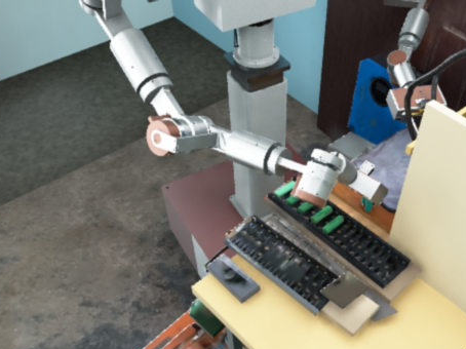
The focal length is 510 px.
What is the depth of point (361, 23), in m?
2.140
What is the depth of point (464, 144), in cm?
93.9
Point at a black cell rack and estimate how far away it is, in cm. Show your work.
Position in the image: (357, 240)
Endpoints: (327, 254), (355, 219)
Span in pixels = sqrt((355 - 327)^2 + (254 - 219)^2) = 45 px
Physical span ≈ 11.6 cm
Distance = focal length * physical span / span in pixels = 510 * 11.6 / 45 = 131.5 cm
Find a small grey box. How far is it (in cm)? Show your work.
Position in the image: (223, 269)
Endpoints: (214, 259), (252, 296)
Span in pixels = sqrt((252 - 214)^2 + (296 - 259)^2) = 53 px
Physical span ≈ 13.3 cm
Distance = focal length * physical span / span in pixels = 510 * 13.3 / 53 = 128.0 cm
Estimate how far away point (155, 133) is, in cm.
107.6
